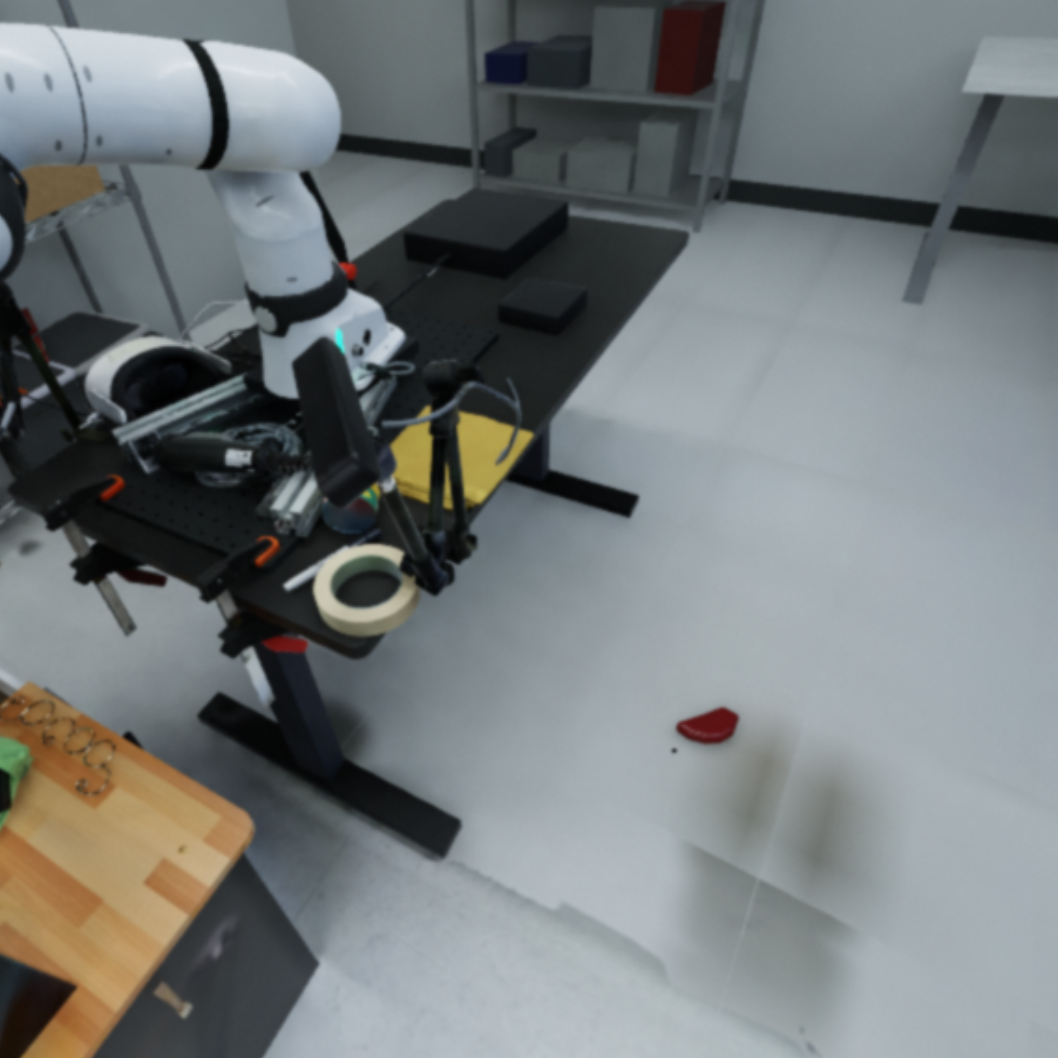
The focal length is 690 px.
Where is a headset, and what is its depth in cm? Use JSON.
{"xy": [118, 393], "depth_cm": 95.6}
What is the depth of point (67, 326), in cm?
218.1
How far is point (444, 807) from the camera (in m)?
1.33
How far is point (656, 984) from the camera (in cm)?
110.4
